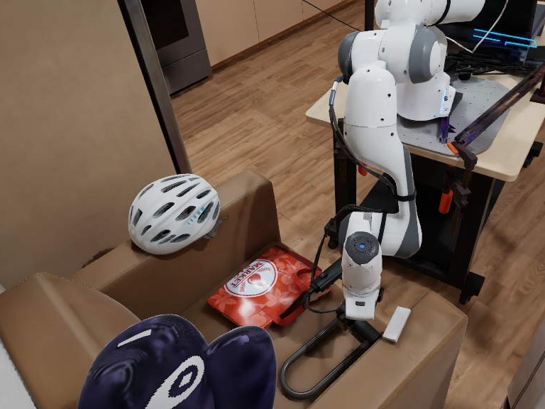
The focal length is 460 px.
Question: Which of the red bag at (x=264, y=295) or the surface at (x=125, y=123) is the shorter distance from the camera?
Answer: red bag at (x=264, y=295)

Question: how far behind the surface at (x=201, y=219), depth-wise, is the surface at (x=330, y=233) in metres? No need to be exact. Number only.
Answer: 0.8

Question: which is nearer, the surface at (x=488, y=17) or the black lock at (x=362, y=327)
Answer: black lock at (x=362, y=327)

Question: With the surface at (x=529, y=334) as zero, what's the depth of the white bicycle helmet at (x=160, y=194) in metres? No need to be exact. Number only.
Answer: -0.5

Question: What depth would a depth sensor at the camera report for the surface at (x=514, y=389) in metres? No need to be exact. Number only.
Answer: 1.1

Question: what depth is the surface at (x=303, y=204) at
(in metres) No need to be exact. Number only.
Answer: 2.3

